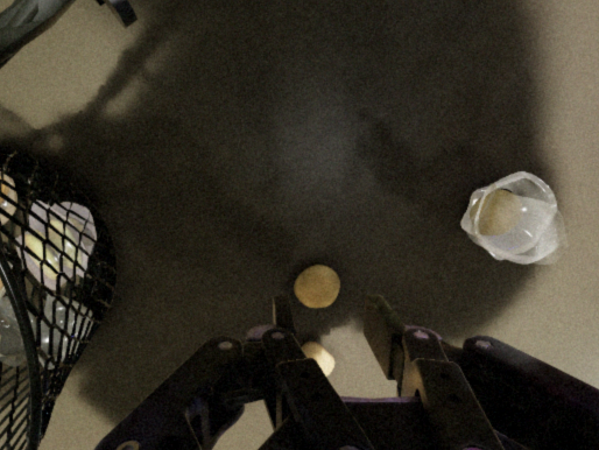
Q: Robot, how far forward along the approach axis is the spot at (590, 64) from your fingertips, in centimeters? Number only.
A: 2.8
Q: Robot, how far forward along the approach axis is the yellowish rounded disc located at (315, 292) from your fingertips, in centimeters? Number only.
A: 1.8
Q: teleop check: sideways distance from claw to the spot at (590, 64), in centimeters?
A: 12.3 right
